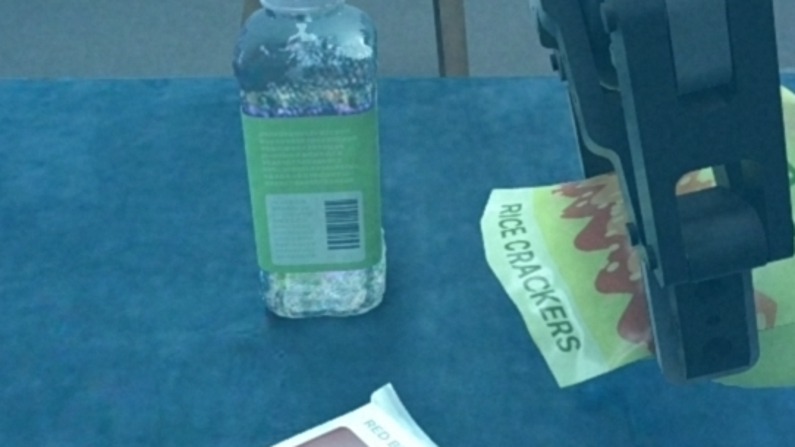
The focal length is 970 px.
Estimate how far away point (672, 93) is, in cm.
15.9
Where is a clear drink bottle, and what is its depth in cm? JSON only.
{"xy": [313, 245], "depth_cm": 41.7}
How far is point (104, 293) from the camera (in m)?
0.46
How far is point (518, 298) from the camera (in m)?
0.25
